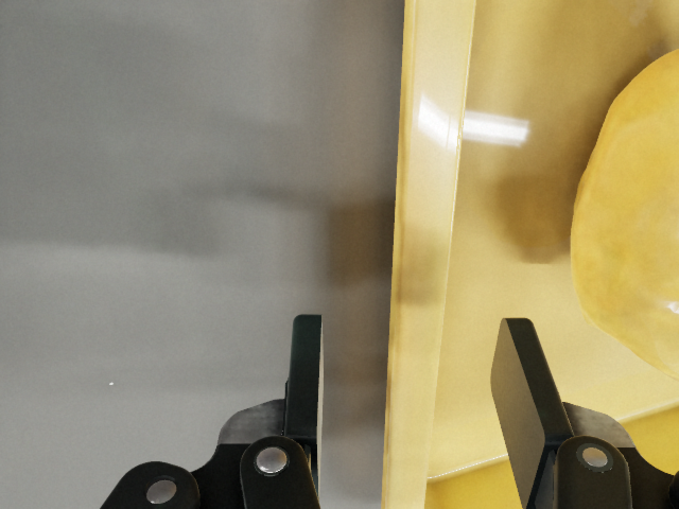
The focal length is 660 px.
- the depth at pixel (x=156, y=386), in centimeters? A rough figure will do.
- 20cm
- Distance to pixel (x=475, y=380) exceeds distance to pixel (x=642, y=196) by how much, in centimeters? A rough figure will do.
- 8cm
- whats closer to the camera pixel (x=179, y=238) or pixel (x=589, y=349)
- pixel (x=179, y=238)
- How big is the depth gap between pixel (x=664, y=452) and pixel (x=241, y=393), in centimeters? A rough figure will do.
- 7cm
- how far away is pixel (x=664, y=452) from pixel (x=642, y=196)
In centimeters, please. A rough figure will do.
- 17cm
